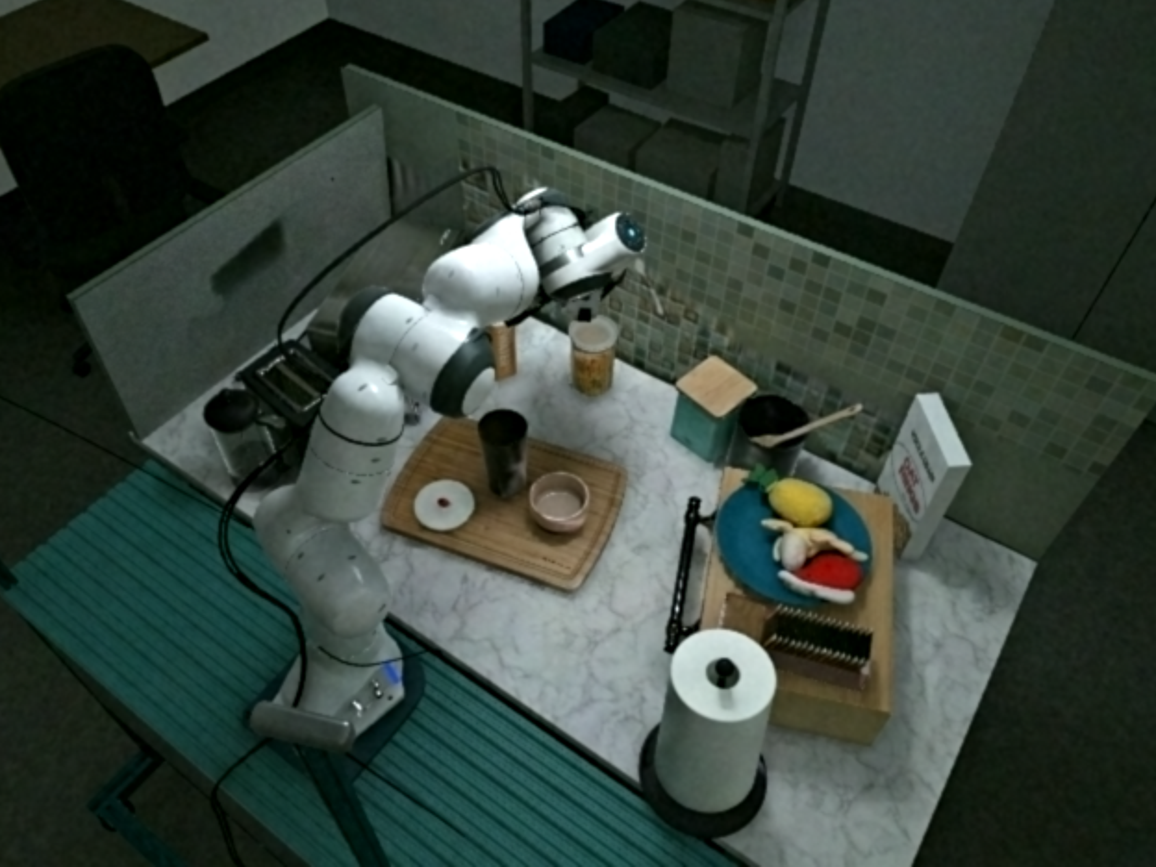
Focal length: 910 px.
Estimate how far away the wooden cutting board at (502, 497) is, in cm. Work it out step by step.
Physical span ≈ 43.1 cm
Edge pixels: (404, 465), (611, 534)
Apparent span = √((611 - 404)² + (534 - 465)²) = 218 px
Depth = focal length × physical span / apparent span = 910 × 43.1 / 218 = 179.9 cm
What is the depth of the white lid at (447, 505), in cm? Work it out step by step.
Physical span ≈ 11.1 cm
Edge pixels: (415, 505), (474, 505)
Apparent span = 474 - 415 = 59 px
Depth = focal length × physical span / apparent span = 910 × 11.1 / 59 = 171.2 cm
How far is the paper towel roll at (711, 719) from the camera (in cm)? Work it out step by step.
Physical span ≈ 13.7 cm
Edge pixels: (663, 710), (765, 731)
Apparent span = √((765 - 663)² + (731 - 710)²) = 104 px
Depth = focal length × physical span / apparent span = 910 × 13.7 / 104 = 119.9 cm
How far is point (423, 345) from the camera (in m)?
1.11
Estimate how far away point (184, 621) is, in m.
1.61
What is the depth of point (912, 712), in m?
1.47
